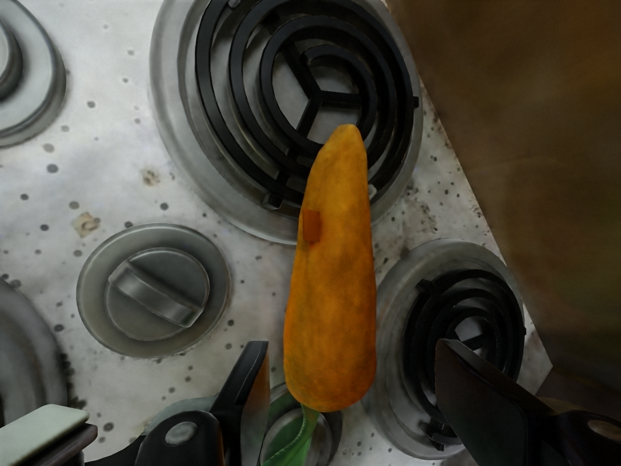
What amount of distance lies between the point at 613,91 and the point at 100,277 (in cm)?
20.7

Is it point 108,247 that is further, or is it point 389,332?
point 389,332

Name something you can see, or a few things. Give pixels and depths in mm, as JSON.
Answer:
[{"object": "hob knob", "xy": [173, 276], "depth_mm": 102}, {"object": "toy carrot", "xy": [344, 250], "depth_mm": 93}]

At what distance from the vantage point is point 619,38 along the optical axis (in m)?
0.098

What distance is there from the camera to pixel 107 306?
0.094 metres

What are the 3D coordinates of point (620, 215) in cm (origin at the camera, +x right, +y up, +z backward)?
(14.7, 0.8, -13.0)

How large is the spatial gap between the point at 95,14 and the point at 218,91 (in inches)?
1.90

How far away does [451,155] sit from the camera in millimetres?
175

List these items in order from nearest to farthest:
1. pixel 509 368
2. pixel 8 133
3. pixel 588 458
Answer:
pixel 588 458 < pixel 8 133 < pixel 509 368

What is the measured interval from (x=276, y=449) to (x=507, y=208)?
185mm

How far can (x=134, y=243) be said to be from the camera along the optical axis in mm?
101

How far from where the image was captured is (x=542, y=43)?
0.114 meters

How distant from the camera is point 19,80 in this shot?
3.46 inches

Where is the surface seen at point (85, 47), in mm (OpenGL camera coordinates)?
(-82, 67, -99)

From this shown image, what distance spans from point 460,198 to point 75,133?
201mm

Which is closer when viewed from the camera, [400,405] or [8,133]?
[8,133]

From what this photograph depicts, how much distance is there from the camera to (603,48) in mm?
102

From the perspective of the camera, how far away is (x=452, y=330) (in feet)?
0.503
